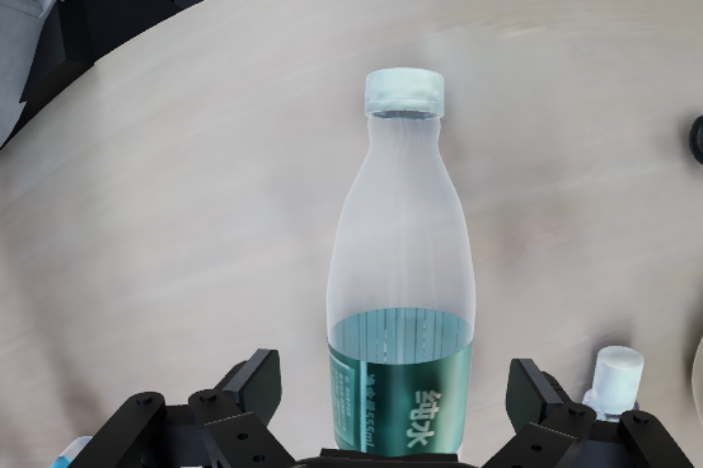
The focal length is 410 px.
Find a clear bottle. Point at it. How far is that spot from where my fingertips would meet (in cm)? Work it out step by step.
Where the fingertips would meet: at (394, 372), depth ≈ 15.5 cm
Clear bottle: at (425, 317), depth ≈ 14.7 cm
Forward = object depth − fingertip depth = 14.7 − 15.5 = -0.8 cm
Right of the fingertips ≈ 1.1 cm
Down from the fingertips ≈ -2.1 cm
Total distance = √(forward² + right² + down²) = √((-0.8)² + 1.1² + (-2.1)²) = 2.5 cm
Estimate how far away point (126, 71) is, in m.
0.172
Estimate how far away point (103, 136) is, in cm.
18.3
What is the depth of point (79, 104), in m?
0.176
